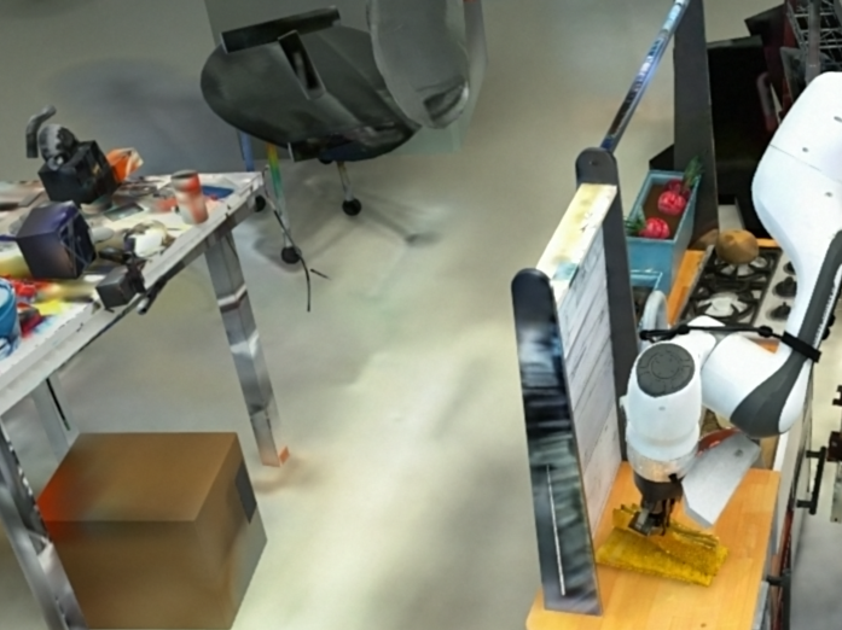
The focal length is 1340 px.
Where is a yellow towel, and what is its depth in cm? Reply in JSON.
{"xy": [701, 566], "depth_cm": 183.8}
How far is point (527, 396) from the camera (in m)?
1.60
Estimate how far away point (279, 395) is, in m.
3.30
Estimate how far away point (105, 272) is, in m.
2.44
